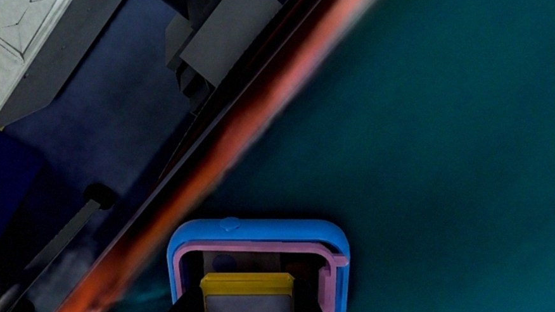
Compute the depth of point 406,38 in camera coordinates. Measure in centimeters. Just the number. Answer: 8.8
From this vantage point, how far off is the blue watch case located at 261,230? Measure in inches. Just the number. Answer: 3.9
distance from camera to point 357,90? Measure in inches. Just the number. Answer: 3.6
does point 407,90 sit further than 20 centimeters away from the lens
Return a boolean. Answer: false
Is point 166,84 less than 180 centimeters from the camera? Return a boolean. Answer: true
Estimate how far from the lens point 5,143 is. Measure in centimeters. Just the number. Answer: 86.8
